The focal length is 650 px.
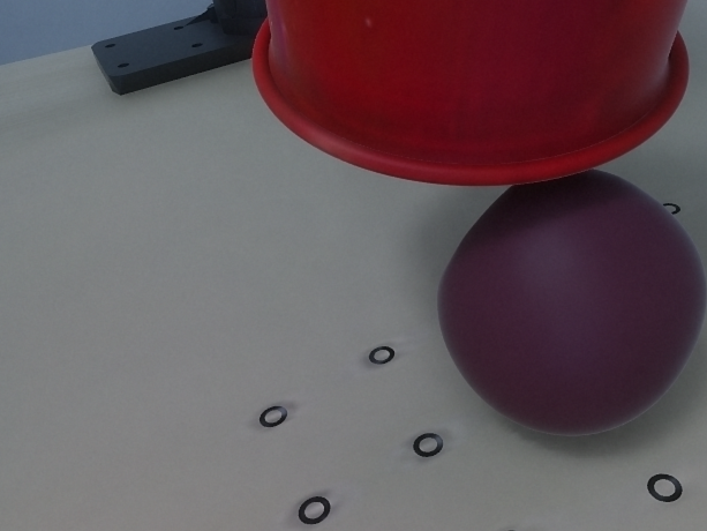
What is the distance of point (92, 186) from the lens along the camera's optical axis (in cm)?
26.0

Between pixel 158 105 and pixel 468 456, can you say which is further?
pixel 158 105

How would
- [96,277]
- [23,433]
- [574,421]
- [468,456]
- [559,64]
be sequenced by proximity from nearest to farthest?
1. [559,64]
2. [574,421]
3. [468,456]
4. [23,433]
5. [96,277]

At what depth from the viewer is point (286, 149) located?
10.40 inches

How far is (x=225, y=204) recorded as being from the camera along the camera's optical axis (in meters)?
0.235

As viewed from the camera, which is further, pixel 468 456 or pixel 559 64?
pixel 468 456

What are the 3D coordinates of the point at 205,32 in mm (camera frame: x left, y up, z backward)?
(83, 131, -367)

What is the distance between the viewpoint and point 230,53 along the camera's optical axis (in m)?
0.347

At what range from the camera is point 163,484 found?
0.144 meters

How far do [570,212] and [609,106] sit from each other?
1.9 cm

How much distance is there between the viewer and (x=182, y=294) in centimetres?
19.7

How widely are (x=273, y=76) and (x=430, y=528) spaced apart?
9.4cm

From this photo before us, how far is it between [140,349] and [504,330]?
0.108 metres

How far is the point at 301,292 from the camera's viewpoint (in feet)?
0.624

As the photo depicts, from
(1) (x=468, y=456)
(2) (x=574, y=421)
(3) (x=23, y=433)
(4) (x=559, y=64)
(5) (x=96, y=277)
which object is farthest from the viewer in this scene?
(5) (x=96, y=277)

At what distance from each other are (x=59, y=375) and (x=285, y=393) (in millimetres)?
64

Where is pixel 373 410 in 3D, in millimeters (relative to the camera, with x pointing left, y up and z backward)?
(-5, -34, -152)

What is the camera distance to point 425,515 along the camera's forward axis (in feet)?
0.425

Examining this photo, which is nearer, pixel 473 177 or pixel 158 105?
pixel 473 177

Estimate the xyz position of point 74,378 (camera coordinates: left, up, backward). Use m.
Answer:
(0.074, -0.030, -0.174)

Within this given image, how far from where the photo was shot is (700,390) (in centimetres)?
14.4

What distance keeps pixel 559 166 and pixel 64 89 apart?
0.322 meters

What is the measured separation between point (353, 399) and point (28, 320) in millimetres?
107
